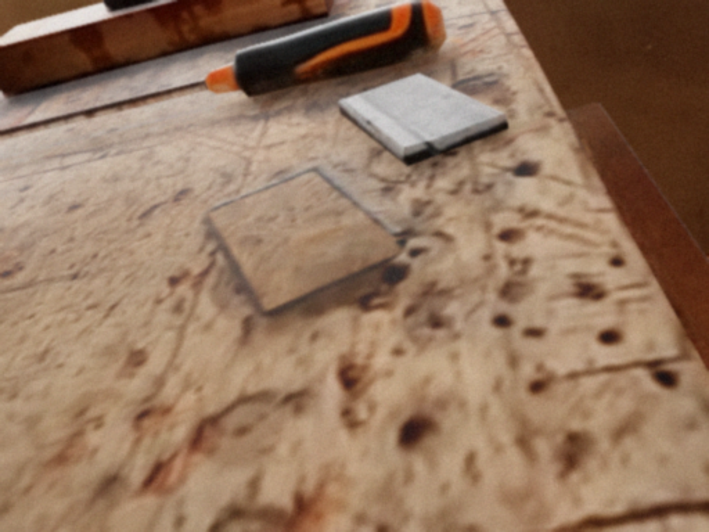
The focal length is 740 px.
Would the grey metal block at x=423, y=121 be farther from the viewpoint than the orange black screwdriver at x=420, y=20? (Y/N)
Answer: N.
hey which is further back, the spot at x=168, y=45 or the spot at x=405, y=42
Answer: spot at x=168, y=45
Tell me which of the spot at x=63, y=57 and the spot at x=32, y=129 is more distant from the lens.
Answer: spot at x=63, y=57
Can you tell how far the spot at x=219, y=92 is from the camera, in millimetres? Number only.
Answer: 425
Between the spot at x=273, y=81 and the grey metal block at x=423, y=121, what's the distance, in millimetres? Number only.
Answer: 126
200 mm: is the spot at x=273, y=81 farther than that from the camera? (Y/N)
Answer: Y.
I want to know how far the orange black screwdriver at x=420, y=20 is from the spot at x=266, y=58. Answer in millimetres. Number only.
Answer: 86
